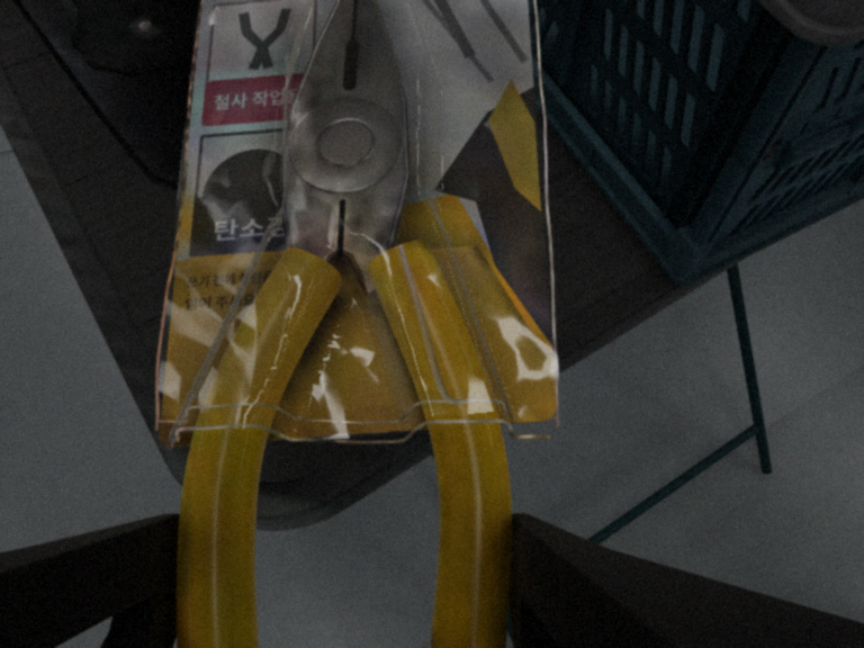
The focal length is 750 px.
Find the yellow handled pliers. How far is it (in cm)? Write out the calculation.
Pixel: (335, 147)
Opposite edges: (161, 324), (555, 324)
Size in the image = 555 - 161 = 394 px
True size: about 7.0 cm
Distance from the camera = focal length * true size / size in the image = 750 * 7.0 / 394 = 13.3 cm
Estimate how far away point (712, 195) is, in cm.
24.9
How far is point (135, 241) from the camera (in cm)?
29.5
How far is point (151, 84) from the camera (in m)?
0.33
